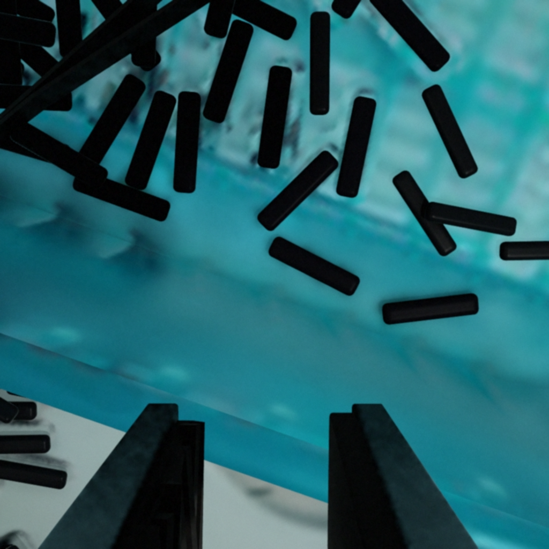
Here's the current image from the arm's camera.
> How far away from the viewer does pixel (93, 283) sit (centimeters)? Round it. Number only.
12
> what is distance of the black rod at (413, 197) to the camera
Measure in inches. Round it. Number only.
6
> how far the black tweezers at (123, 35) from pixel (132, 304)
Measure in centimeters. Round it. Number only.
6
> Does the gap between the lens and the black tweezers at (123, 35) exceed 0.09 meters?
Yes.
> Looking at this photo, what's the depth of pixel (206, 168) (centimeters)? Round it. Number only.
16
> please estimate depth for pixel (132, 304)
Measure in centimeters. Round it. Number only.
12
